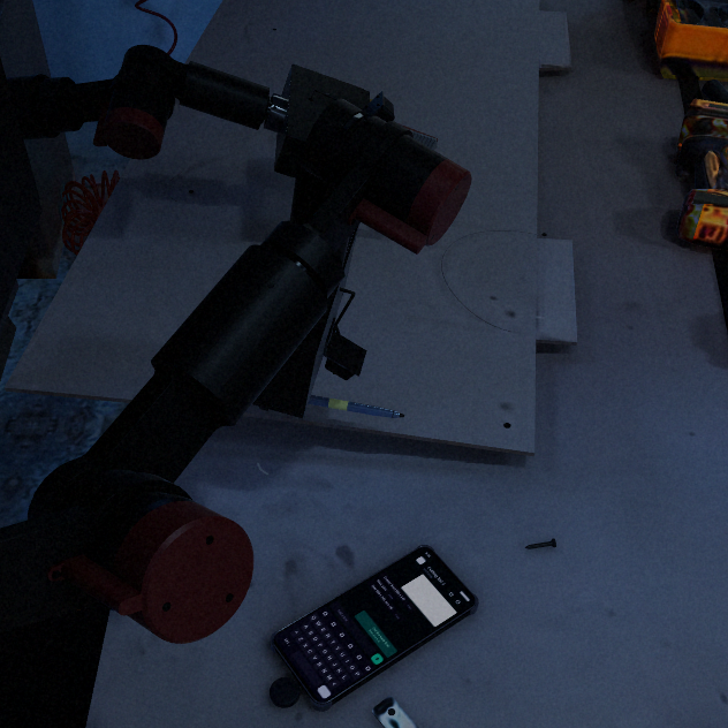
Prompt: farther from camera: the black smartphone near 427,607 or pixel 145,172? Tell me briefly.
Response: pixel 145,172

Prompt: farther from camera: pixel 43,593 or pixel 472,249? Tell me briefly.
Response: pixel 472,249

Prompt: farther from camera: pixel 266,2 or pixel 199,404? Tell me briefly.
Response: pixel 266,2

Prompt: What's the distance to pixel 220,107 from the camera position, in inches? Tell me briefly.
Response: Looks like 38.0 inches.

